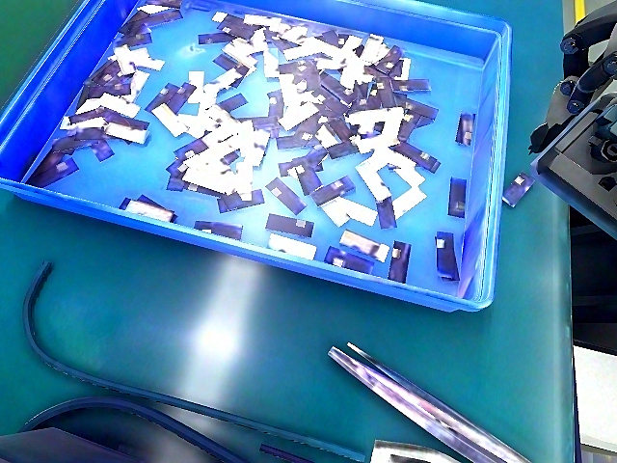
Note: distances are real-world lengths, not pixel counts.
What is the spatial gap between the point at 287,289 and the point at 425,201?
122 millimetres

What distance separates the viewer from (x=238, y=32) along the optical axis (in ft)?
1.10

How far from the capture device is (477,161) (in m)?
0.29

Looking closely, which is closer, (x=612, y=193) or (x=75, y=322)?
(x=612, y=193)

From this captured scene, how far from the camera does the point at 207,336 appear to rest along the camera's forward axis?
0.815ft

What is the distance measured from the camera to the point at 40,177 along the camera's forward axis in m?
0.28

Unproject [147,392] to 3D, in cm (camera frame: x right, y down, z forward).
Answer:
(-9.8, 9.8, 23.0)

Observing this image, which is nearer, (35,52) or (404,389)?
(404,389)

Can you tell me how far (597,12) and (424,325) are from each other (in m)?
0.20

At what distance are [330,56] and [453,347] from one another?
259 millimetres

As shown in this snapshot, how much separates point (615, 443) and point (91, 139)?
2.892 feet

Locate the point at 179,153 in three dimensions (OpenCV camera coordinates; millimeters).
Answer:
(-98, -59, 287)

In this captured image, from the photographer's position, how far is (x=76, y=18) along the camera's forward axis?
294mm

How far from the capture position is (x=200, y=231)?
0.23 m

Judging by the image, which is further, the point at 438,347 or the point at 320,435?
the point at 438,347

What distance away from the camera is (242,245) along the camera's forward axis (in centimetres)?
22.6

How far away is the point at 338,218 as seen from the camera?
272 millimetres
